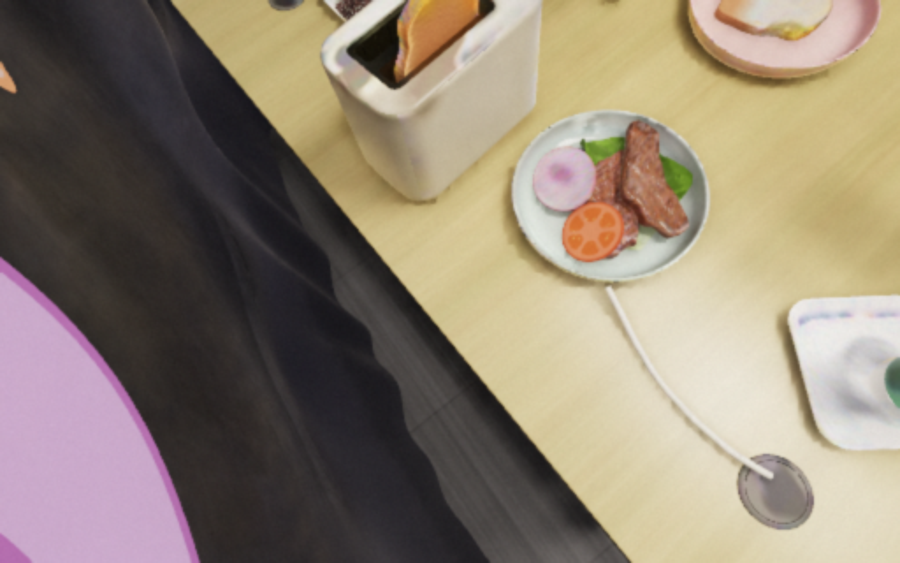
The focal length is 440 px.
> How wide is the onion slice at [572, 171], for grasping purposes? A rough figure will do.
Best guess: 7 cm.
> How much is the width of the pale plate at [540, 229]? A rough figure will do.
My estimate is 21 cm.
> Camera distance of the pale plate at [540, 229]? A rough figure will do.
51 cm.
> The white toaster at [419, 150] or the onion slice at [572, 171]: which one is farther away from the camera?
That's the onion slice.
